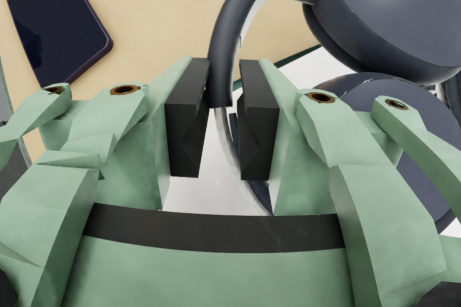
### How far are you from the black phone at column 35, row 3? Measure from the fingertips. Reply in plain English.
Approximately 230 mm.

